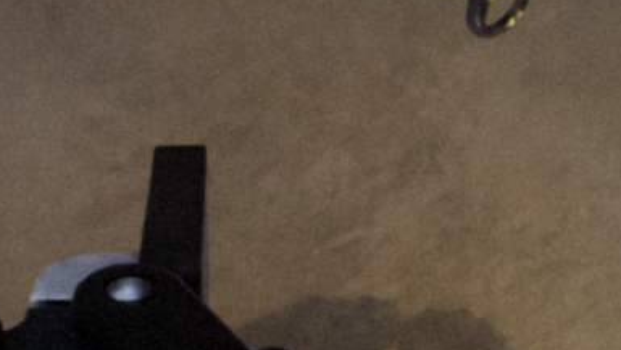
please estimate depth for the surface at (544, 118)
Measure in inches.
12.0
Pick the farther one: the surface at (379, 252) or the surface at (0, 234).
surface at (379, 252)
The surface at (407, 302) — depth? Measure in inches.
11.8
